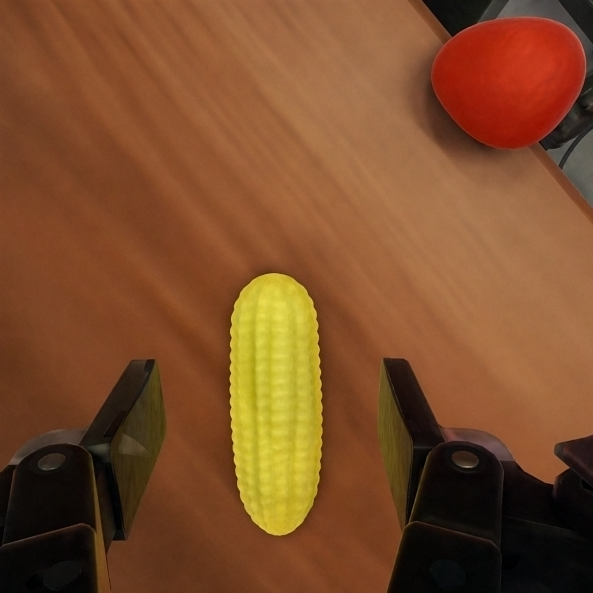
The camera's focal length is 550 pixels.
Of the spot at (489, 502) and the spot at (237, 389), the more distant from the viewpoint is the spot at (237, 389).
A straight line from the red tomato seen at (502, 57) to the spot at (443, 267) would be 7.5 cm long.
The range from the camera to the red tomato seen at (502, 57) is 16.7 cm.
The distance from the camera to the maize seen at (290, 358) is 18.2 cm.
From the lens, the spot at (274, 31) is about 20.5 cm away.
